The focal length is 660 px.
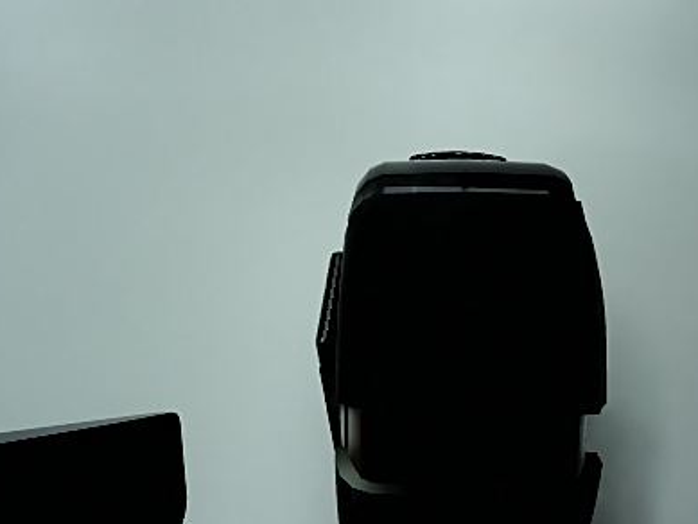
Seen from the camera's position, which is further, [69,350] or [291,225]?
[291,225]

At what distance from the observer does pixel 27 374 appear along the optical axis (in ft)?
0.64

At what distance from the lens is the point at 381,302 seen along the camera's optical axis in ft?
0.31

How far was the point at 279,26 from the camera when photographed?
1.131 feet

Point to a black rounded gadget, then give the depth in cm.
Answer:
(442, 293), 9.5 cm

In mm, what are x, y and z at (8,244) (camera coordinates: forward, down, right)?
(235, -6, -114)

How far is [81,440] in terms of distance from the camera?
0.06m

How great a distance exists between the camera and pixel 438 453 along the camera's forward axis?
9.4cm

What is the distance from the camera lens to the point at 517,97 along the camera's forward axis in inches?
11.25

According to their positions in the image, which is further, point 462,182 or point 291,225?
point 291,225

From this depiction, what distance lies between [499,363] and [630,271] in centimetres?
13.6

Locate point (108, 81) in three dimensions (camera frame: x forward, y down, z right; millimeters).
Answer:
(311, -81, -108)

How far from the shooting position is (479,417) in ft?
0.31

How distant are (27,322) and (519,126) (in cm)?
19.3

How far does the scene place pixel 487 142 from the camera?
263 millimetres

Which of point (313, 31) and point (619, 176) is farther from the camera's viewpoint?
point (313, 31)
